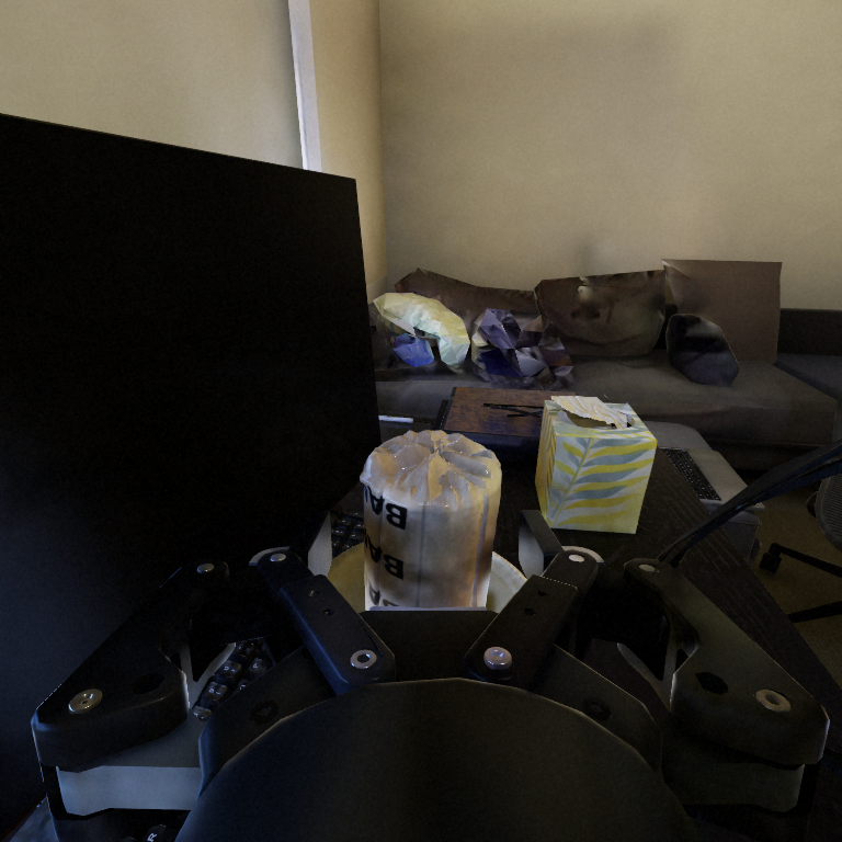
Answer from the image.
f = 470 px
(1) In the wrist camera image, what side-to-side and up-down translation aligns the tool tip with the spot at column 189, row 440?
Solution: 15 cm to the left / 1 cm up
(2) Is my hand nearer to the tissue box @ column 595, row 480 or to the spot at column 47, row 690?
Solution: The spot at column 47, row 690
(3) Find the gripper displacement, left-right and up-down in the camera view, that aligns it with the spot at column 107, row 277.
Solution: 16 cm to the left / 10 cm up
(4) In the direction the fingers point, how far is the spot at column 189, row 440 ahead of the jaws?
Solution: About 11 cm
(5) From the tips of the fingers, how far forward along the approach axis is the spot at column 107, row 277?
Solution: About 7 cm
